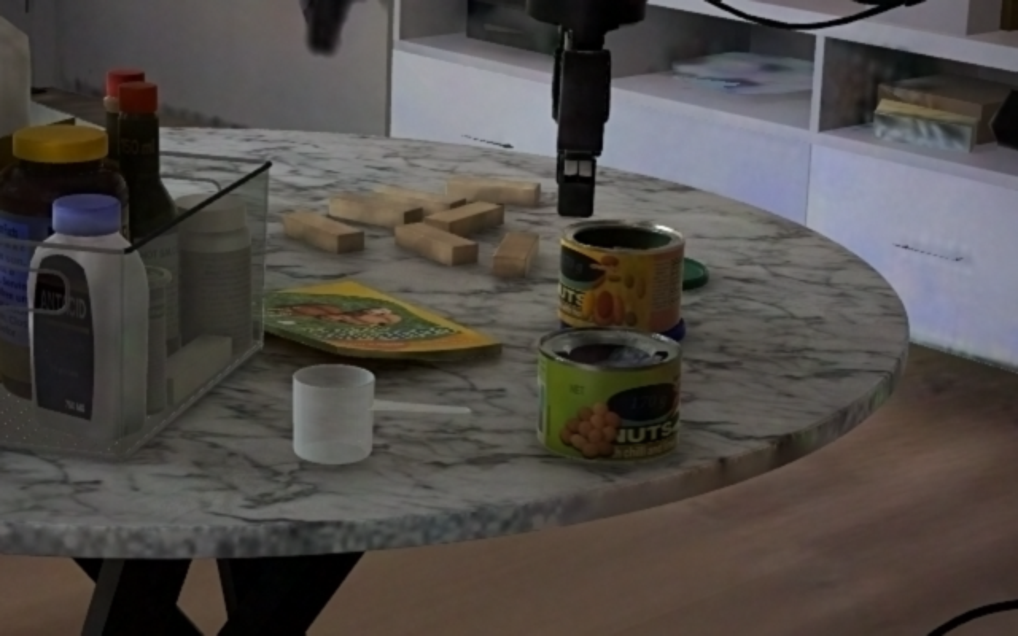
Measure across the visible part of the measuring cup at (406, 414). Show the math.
Physical size ~ 10.1 cm
Edge pixels: (292, 414), (469, 414)
Apparent size = 469 - 292 = 177 px
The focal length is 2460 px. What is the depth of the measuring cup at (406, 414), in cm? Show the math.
Depth = focal length * physical size / apparent size = 2460 * 10.1 / 177 = 140.4 cm
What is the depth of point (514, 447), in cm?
145.6
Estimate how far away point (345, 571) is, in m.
1.827
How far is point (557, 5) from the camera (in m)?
1.476
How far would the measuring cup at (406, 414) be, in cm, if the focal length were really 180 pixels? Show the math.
Depth = focal length * physical size / apparent size = 180 * 10.1 / 177 = 10.3 cm
